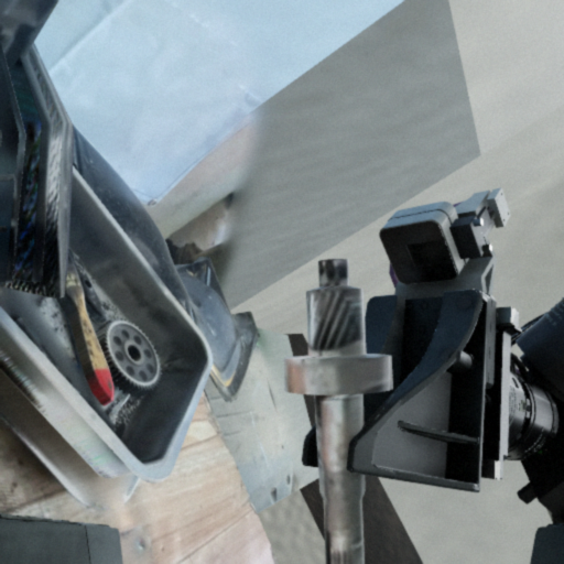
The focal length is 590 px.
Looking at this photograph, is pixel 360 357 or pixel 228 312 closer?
pixel 360 357

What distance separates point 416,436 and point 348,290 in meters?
0.081

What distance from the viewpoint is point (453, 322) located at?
30.1 centimetres

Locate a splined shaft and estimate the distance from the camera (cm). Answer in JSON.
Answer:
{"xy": [353, 372], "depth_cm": 23.8}

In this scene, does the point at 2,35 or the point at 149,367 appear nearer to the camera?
the point at 2,35

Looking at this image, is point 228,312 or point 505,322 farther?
point 228,312

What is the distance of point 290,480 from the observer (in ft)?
3.429

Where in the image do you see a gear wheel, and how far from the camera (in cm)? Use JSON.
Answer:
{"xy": [125, 356], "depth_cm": 49.7}

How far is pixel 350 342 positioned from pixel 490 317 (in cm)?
9.7

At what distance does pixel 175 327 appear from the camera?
55.7 centimetres

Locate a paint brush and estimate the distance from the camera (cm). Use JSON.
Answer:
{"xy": [104, 384], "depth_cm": 45.5}

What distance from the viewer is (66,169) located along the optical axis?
272 millimetres

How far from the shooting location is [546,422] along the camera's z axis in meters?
0.370

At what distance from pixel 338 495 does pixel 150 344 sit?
1.084 ft

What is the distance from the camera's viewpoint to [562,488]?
355mm

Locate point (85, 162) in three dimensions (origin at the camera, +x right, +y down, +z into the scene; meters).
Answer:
(-0.204, -0.124, 0.608)

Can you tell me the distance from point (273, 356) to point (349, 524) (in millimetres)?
1034

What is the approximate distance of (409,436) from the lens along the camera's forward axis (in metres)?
0.271

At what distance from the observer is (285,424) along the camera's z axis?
1.151 metres

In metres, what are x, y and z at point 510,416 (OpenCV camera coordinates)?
(0.130, 0.076, 0.332)
